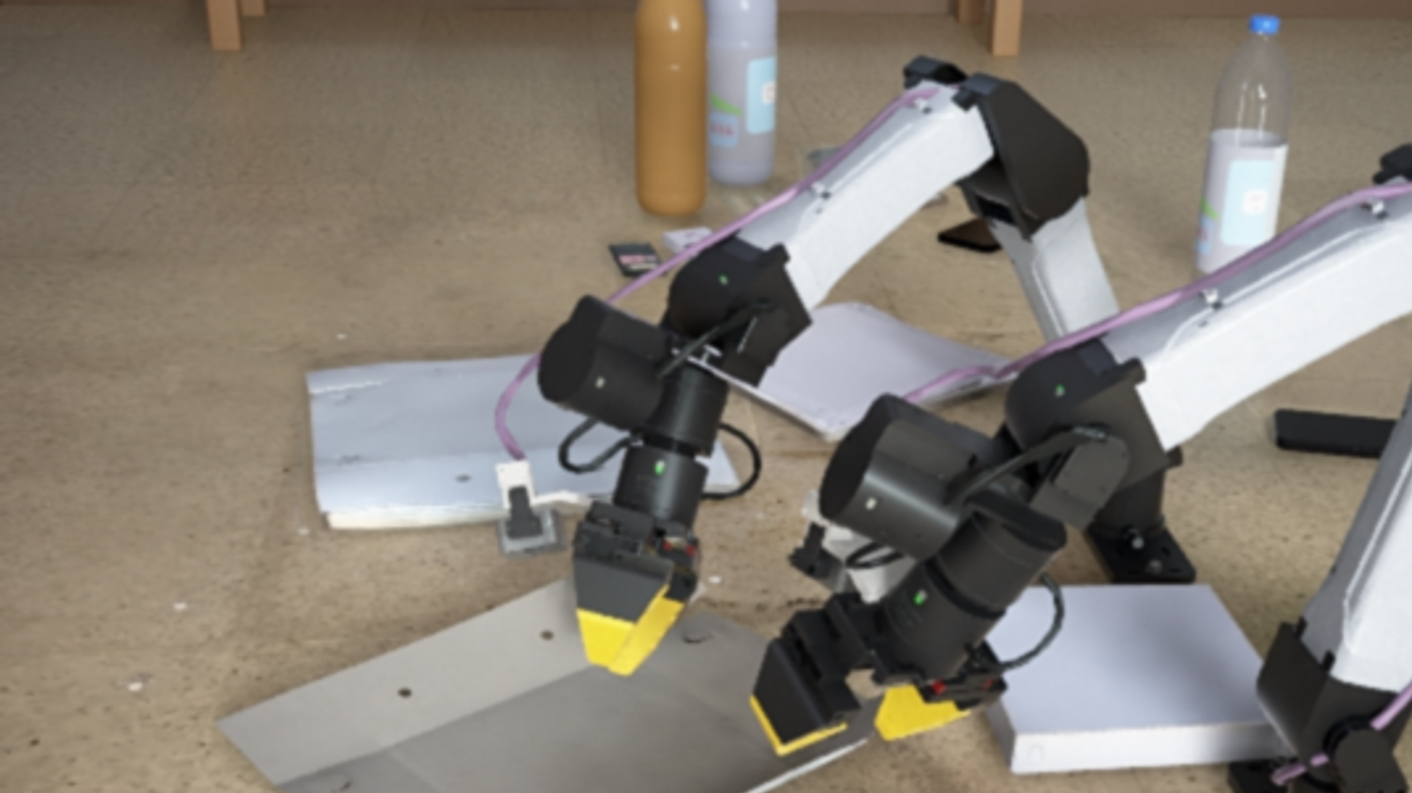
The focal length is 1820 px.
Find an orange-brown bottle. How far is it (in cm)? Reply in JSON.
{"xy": [657, 61], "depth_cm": 221.5}
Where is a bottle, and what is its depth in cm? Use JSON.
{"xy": [1239, 130], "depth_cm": 198.8}
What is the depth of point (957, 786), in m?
1.20
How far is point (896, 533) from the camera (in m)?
0.94
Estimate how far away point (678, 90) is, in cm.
222.9
